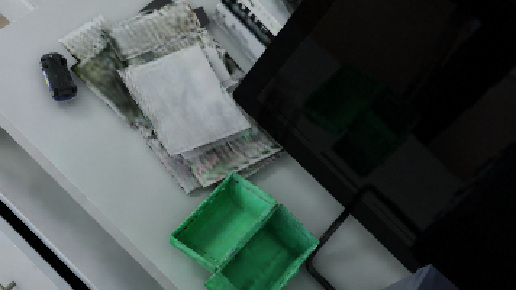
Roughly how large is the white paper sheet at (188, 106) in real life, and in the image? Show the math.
True span ≈ 15.2 cm
Edges: (158, 58), (211, 143)
Span in the image = √((211 - 158)² + (143 - 58)²) = 100 px
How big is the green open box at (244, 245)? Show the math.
True span ≈ 15.6 cm
Edges: (200, 203), (285, 285)
Span in the image = √((285 - 200)² + (285 - 203)²) = 118 px
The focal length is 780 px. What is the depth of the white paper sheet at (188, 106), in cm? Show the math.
Distance from the camera = focal length × true span / span in the image = 780 × 15.2 / 100 = 118.6 cm
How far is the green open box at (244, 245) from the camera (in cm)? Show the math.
Distance from the camera = focal length × true span / span in the image = 780 × 15.6 / 118 = 103.1 cm
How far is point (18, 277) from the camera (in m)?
1.245
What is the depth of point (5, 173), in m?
1.188
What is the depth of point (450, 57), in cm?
87.4
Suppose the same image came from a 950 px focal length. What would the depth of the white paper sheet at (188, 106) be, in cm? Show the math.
Distance from the camera = focal length × true span / span in the image = 950 × 15.2 / 100 = 144.4 cm
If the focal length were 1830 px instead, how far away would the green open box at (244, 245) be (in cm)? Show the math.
Distance from the camera = focal length × true span / span in the image = 1830 × 15.6 / 118 = 241.9 cm
